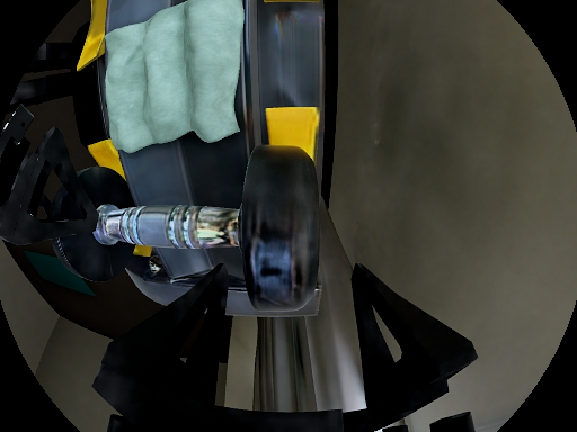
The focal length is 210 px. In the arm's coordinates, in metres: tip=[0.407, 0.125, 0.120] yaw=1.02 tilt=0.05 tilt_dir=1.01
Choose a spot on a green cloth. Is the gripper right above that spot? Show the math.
Green cloth: at (176, 55)
Where the gripper would land: (284, 195)
Gap right in the image ≈ -0.077 m
Gap up in the image ≈ 0.127 m
Image right, in the arm's axes = (cos(yaw), sin(yaw)) = (cos(1.02), sin(1.02)) = (0.523, 0.852)
Image up, in the arm's axes = (-sin(yaw), cos(yaw)) = (-0.852, 0.523)
Move = gap right × image right + gap up × image up = -0.077 × (0.523, 0.852) + 0.127 × (-0.852, 0.523) = (-0.148, 0.001) m
Target = tip + move = (0.407, 0.125) + (-0.148, 0.001) = (0.259, 0.126) m
Distance to move = √((-0.148)² + 0.001²) = 0.148 m
Lined up (within 0.02 m)? 0.148 ≥ 0.02, so no
